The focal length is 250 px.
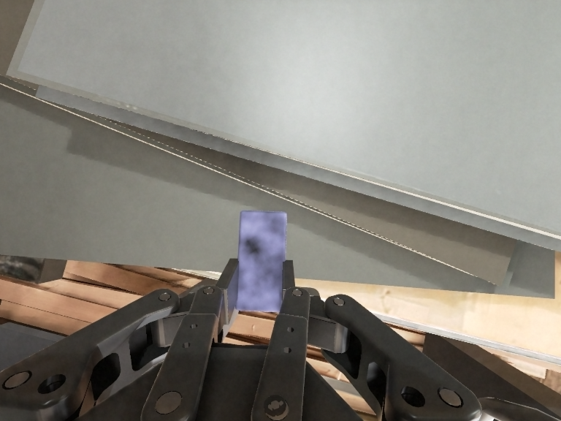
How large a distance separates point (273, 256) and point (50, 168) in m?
0.271

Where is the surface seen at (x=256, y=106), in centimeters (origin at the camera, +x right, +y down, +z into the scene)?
(-1.8, -7.9, 18.9)

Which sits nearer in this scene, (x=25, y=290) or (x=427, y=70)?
(x=427, y=70)

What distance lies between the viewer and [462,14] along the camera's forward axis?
19.1cm

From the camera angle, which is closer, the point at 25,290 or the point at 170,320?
the point at 170,320

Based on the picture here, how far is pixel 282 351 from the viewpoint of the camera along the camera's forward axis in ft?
0.248

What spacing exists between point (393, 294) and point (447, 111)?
0.187m

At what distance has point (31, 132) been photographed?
0.266 m

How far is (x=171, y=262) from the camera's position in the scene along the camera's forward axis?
253mm

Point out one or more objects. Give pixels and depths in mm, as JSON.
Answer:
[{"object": "grey board", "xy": [166, 131], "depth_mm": 207}, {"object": "wooden strip", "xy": [85, 313], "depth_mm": 973}]

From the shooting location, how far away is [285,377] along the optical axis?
6.7 cm

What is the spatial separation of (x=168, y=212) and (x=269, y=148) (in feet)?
0.451

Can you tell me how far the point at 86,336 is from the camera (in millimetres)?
85

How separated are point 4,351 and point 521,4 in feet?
1.893

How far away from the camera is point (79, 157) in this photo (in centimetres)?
26.3

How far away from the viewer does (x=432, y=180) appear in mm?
182

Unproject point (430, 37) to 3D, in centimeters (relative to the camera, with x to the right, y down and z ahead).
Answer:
(11.4, -13.2, 19.0)

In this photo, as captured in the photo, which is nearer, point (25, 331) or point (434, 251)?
point (434, 251)
